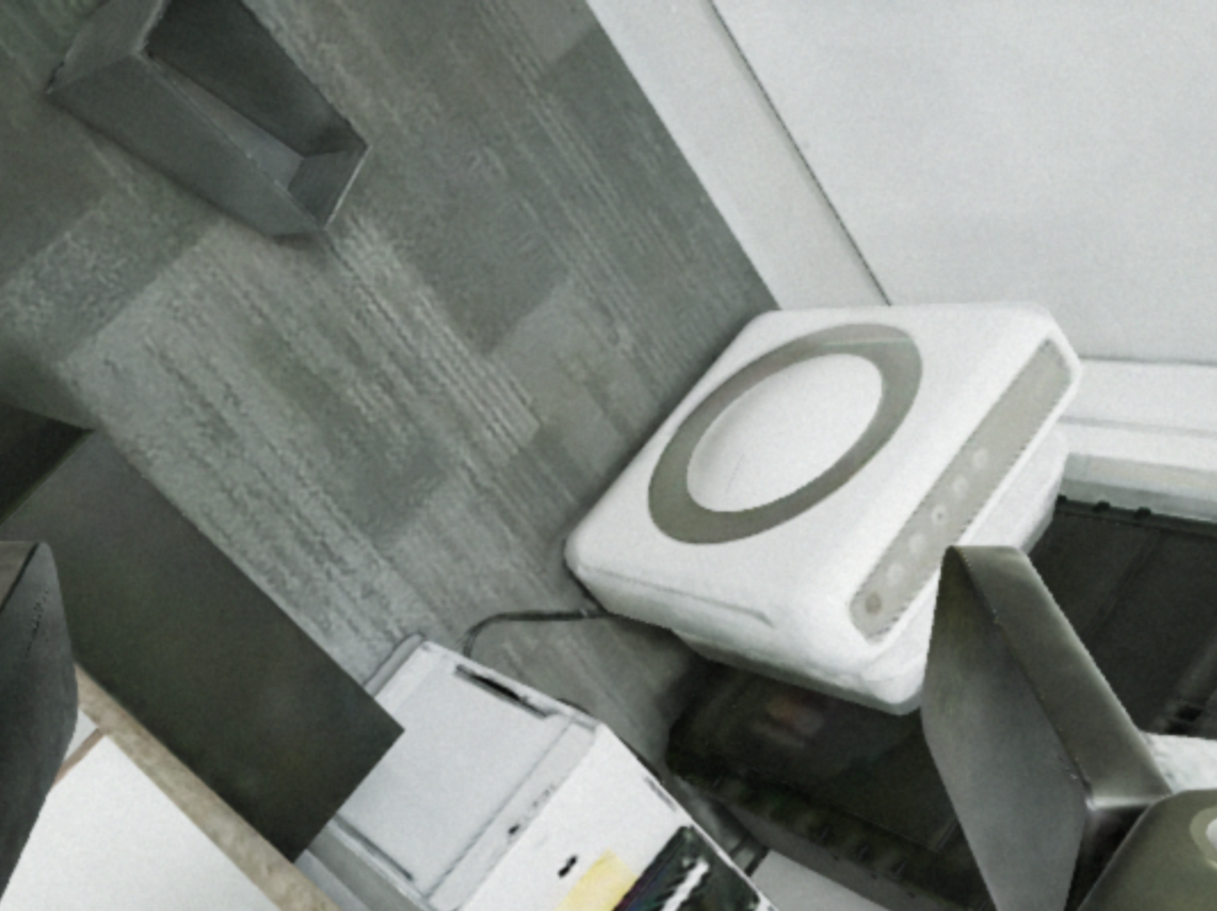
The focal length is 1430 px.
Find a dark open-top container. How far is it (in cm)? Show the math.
Position in the image: (245, 106)
Edges: (91, 13), (353, 182)
Apparent size = √((353 - 91)² + (182 - 13)²) = 312 px
Real size ≈ 27.5 cm
Depth = focal length · real size / apparent size = 1430 · 27.5 / 312 = 126.0 cm
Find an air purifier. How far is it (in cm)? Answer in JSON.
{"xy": [745, 551], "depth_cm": 138.2}
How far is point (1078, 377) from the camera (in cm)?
140.3
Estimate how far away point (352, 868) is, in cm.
157.6
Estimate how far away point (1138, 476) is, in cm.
154.7
